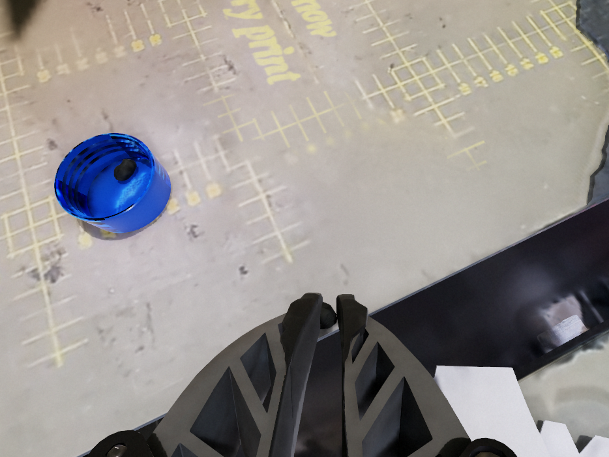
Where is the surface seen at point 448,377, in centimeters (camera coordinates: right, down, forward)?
(5.8, 5.9, 15.1)

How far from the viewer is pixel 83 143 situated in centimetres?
17.7

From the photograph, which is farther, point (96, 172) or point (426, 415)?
point (96, 172)

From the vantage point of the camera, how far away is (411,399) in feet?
0.239

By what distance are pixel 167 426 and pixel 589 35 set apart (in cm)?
26.7

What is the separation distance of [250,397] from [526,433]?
0.397ft

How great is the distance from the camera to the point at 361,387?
8.2 cm

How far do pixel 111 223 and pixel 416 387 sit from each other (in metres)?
0.143

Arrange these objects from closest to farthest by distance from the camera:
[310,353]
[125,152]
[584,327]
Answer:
1. [310,353]
2. [125,152]
3. [584,327]

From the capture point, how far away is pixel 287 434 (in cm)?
8.0

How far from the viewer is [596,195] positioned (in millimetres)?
169

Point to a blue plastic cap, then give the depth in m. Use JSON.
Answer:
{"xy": [82, 184], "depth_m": 0.188}

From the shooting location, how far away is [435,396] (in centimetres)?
7.1

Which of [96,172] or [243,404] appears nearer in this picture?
[243,404]

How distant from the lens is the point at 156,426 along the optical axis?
769 mm

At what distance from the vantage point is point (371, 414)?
0.226 ft

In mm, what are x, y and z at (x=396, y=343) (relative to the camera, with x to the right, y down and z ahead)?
(22, 26, 88)

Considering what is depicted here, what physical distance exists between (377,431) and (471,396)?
9.7 cm
